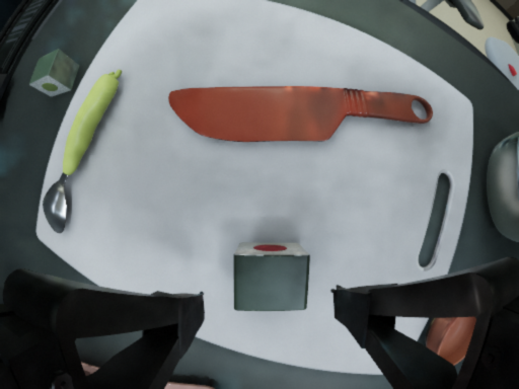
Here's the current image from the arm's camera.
Hand cam up/down from the tool axis for the point at 104,71 - up
horizontal and vertical gripper correction for the point at 46,249 - 20.7 centimeters to the left, then 0.0 centimeters up
side offset from the gripper to the point at 318,200 - 3.4 centimeters to the right
the point at 318,200 along-axis offset from fingertips - 4.0 centimeters
the point at 104,71 lateral side vs the fingertips - left
TCP approach offset of the point at 46,249 - 4.6 centimeters
